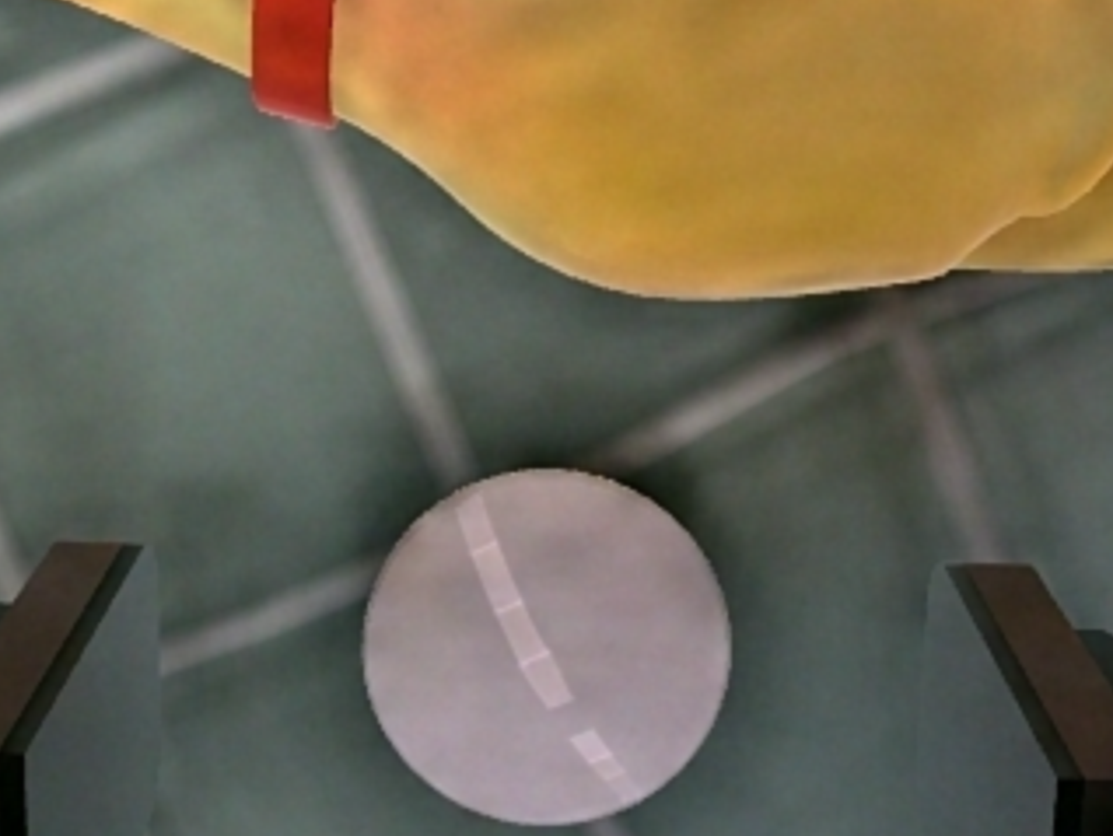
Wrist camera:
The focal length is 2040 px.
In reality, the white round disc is 29 mm wide.
